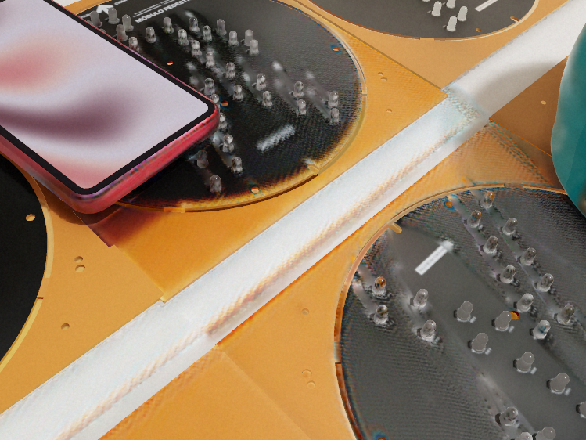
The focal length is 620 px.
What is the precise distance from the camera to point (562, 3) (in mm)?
432

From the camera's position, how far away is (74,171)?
0.900 ft

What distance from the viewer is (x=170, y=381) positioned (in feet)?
0.789

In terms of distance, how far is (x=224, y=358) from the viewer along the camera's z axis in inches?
9.57

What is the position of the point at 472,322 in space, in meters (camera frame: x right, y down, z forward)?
(0.076, 0.044, 0.262)

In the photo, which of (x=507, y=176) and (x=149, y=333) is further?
(x=507, y=176)

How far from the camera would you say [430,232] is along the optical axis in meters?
0.292

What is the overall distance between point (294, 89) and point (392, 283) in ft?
0.424

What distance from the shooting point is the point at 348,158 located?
317 mm

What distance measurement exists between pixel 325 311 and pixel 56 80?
6.91 inches

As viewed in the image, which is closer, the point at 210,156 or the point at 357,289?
the point at 357,289

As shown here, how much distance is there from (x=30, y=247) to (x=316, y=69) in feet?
0.603

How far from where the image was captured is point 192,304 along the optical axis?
0.862ft

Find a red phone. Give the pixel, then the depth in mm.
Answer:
(55, 89), 307 mm

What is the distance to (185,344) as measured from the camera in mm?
251

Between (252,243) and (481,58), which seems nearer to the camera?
(252,243)

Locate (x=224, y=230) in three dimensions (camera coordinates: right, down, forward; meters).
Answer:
(-0.031, 0.005, 0.283)

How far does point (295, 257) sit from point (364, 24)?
0.189m
